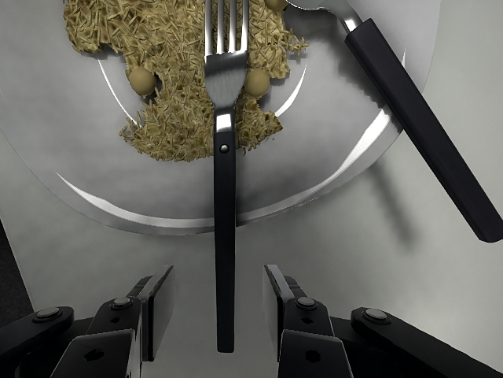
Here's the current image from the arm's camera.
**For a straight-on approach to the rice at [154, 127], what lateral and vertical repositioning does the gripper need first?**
39 mm left, 83 mm up

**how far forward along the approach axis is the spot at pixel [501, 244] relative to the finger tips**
around 52 mm

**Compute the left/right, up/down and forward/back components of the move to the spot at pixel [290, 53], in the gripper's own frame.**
41 mm right, 126 mm up, 21 mm forward

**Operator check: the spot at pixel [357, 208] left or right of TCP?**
right

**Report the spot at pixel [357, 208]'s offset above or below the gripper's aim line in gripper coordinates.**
33 mm up

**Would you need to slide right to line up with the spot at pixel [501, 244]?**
yes

